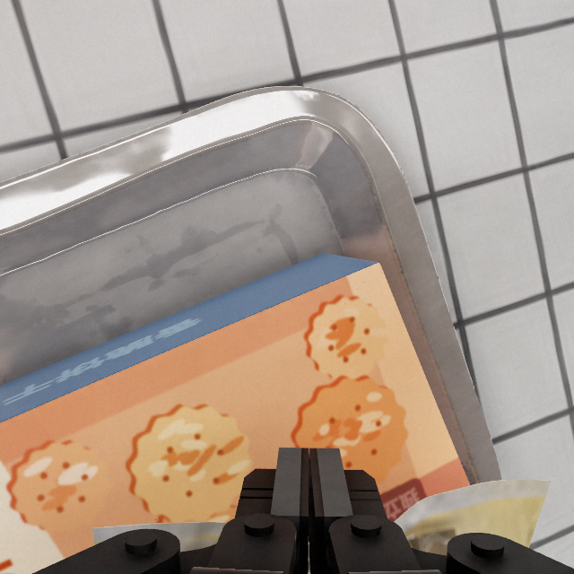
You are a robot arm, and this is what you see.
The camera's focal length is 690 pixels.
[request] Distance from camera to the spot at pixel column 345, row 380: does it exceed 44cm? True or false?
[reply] false
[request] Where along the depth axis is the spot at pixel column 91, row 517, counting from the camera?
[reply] Approximately 17.1cm.
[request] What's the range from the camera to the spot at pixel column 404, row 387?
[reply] Around 19.2cm.
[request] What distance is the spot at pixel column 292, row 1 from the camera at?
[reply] About 21.9cm from the camera.
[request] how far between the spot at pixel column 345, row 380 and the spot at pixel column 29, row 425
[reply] Somewhere around 8.1cm.
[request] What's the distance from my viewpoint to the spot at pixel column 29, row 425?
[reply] It's about 16.4cm away.
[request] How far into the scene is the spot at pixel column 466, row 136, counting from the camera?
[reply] Roughly 24.2cm from the viewpoint.
